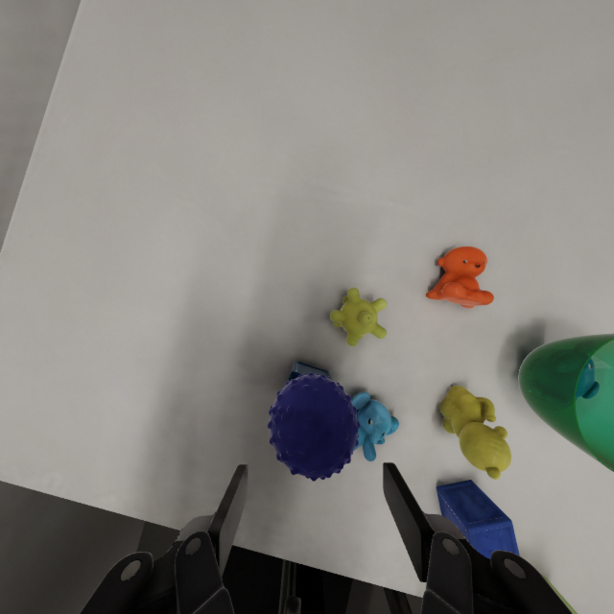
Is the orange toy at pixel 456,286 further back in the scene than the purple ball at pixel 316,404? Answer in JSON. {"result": true}
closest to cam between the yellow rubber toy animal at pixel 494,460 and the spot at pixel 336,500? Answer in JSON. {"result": "yellow rubber toy animal at pixel 494,460"}
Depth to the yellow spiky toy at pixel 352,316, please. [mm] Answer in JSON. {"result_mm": 224}
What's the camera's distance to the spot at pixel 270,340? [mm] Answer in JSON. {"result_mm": 274}
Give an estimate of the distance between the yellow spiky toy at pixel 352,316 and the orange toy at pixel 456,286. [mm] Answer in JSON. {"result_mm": 136}
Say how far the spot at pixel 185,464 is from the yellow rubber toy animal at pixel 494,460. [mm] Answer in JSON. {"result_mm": 385}
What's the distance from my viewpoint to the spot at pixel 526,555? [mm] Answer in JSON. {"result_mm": 264}
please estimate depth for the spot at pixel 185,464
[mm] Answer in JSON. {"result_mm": 269}
